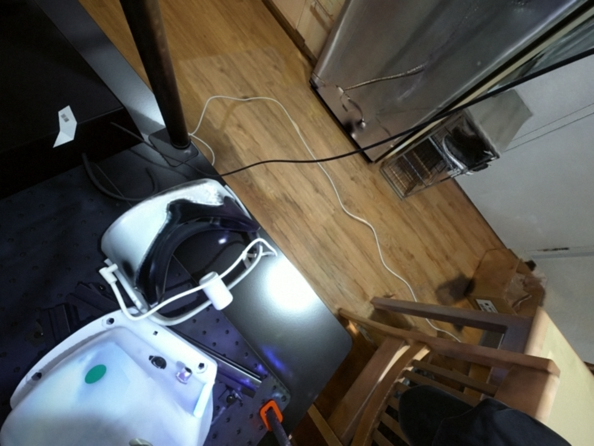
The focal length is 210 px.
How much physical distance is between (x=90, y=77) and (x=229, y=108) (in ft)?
3.693

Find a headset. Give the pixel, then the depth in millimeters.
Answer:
(145, 224), 271 millimeters

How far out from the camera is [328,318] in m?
0.428

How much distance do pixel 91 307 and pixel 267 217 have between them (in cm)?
94.9

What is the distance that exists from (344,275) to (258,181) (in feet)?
2.580

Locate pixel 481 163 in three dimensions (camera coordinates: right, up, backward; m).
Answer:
(1.024, 0.330, -1.137)

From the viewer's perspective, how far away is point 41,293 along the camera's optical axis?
0.286m

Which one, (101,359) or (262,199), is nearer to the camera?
(101,359)

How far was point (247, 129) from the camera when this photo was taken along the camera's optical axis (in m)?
1.303

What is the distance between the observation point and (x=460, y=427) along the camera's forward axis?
303 millimetres

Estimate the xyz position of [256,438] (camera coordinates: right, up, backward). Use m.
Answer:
(-0.065, -0.345, -0.329)

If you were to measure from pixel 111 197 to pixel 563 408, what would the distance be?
3.885 feet

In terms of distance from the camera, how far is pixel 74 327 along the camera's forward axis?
0.909 ft

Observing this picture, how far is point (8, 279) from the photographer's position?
0.912 feet

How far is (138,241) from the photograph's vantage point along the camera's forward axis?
0.870ft

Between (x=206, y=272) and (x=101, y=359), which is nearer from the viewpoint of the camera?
(x=101, y=359)

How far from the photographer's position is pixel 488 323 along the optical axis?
0.736 m
